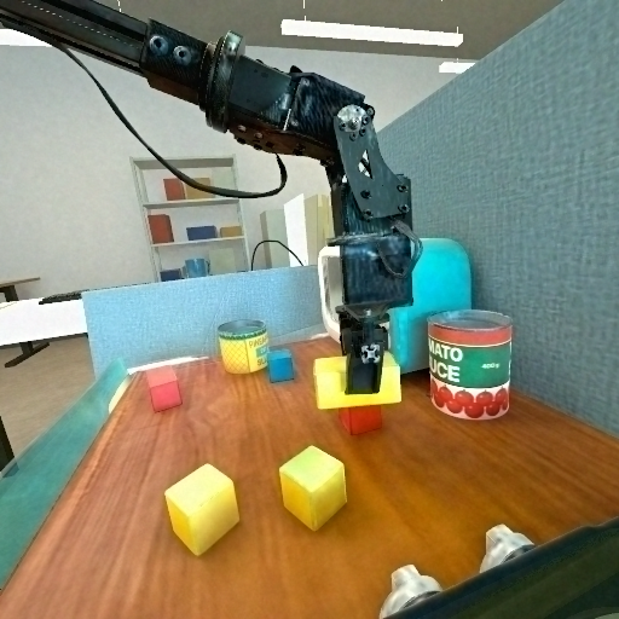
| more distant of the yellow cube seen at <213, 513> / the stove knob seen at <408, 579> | yellow cube |
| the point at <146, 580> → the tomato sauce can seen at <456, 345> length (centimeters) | 25.3 |
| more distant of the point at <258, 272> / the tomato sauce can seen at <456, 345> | point at <258, 272> |
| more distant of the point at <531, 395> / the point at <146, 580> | point at <531, 395> |
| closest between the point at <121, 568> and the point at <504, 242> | point at <121, 568> |
